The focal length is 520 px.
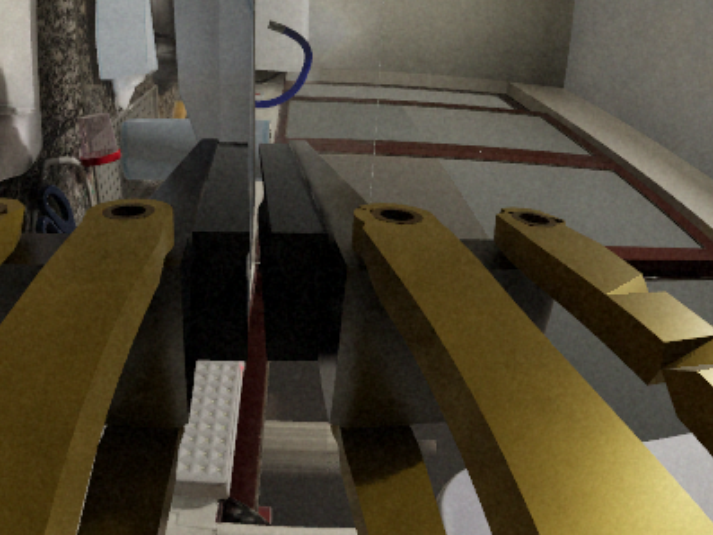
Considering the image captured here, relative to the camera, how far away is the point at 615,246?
96.7cm

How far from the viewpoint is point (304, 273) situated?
0.230 ft

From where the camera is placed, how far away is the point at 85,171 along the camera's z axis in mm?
596

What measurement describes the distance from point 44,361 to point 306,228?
0.150ft

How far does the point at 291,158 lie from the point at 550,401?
0.300 feet

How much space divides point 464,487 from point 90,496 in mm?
317

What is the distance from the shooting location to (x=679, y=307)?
0.042 meters

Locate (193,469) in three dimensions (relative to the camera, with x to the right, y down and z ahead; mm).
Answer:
(-138, 181, 420)

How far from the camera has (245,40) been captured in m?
0.184

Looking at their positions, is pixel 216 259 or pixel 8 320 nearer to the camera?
pixel 8 320

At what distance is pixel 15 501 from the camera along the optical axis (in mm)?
17

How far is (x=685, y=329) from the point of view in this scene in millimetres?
38

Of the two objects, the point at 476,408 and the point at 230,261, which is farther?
the point at 230,261

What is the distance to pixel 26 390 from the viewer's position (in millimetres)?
24

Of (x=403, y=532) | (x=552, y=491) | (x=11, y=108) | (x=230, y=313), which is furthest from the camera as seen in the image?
(x=11, y=108)

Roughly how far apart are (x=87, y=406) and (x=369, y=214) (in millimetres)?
40

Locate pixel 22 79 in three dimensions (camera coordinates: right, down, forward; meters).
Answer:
(-0.302, -0.172, 0.384)

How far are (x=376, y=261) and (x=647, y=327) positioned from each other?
25mm

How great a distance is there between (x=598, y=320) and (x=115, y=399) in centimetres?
5.3

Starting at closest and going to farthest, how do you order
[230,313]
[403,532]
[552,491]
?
[552,491] < [403,532] < [230,313]

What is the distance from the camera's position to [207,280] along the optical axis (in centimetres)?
6.8

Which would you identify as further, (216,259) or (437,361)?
(216,259)

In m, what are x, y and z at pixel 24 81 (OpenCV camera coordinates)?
(-0.303, -0.172, 0.389)
